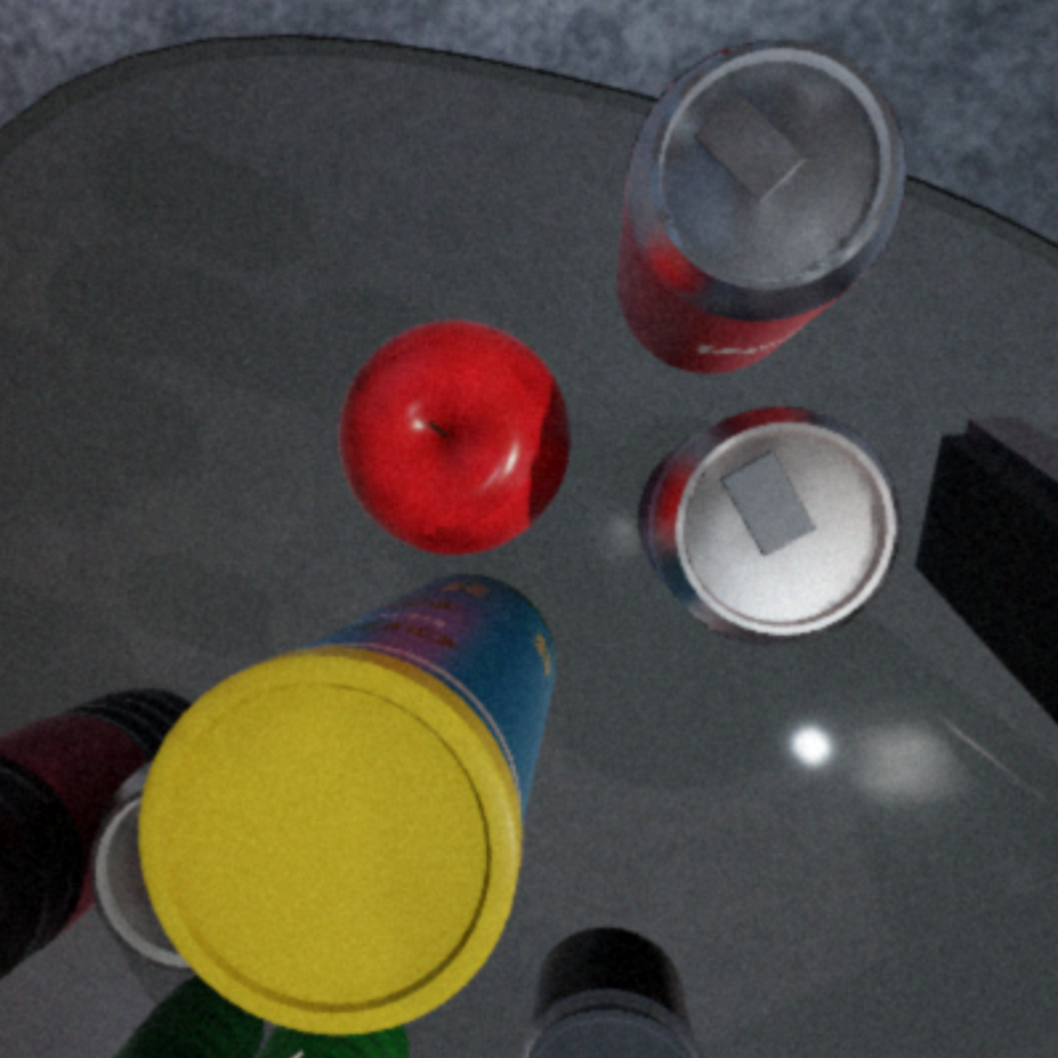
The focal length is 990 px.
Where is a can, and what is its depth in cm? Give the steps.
Pixel: (764, 532)
Edge pixels: (673, 594), (879, 456)
Apparent size = sqrt((879 - 673)^2 + (594 - 456)^2) = 248 px
Actual size ≈ 6.0 cm
Depth = focal length * actual size / apparent size = 990 * 6.0 / 248 = 24.0 cm
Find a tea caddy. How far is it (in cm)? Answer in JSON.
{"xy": [376, 859], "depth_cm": 17.1}
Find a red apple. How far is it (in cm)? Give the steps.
Pixel: (466, 445)
Edge pixels: (372, 355), (536, 519)
Apparent size = sqrt((536 - 372)^2 + (519 - 355)^2) = 232 px
Actual size ≈ 7.1 cm
Depth = focal length * actual size / apparent size = 990 * 7.1 / 232 = 30.3 cm
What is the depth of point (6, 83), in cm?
76.5
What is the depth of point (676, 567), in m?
0.247
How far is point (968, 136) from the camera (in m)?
0.678
